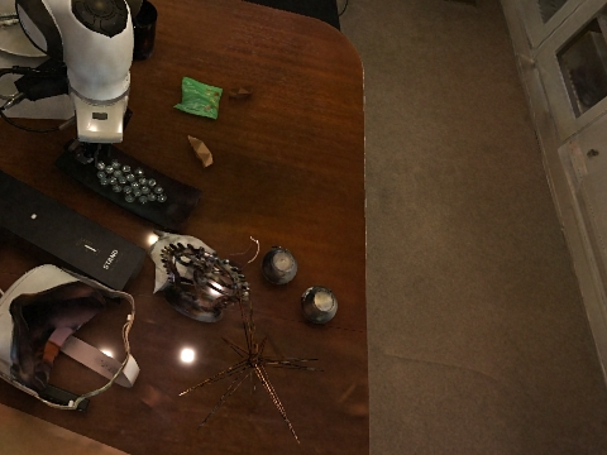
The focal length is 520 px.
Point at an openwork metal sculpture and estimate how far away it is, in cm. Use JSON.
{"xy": [204, 311], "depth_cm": 86.6}
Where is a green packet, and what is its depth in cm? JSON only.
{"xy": [204, 97], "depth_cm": 106.8}
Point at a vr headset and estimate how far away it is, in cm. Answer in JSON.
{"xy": [17, 357], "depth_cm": 70.7}
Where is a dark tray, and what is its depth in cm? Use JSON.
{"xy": [178, 209], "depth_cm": 94.1}
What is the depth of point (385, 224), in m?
2.035
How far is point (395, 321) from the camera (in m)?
1.863
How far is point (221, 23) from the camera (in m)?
1.191
